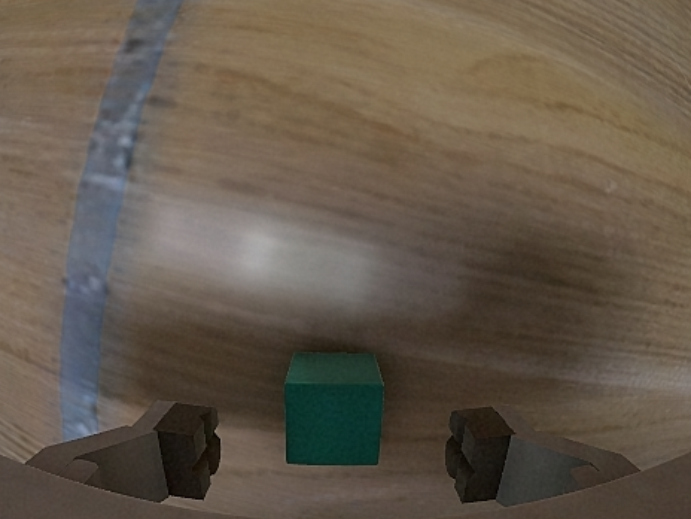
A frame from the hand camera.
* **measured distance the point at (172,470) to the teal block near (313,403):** 1.5 in
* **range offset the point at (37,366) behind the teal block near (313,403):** 0.9 in
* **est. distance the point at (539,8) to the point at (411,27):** 2.1 in
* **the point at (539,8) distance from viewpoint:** 4.3 in
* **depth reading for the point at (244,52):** 4.2 in
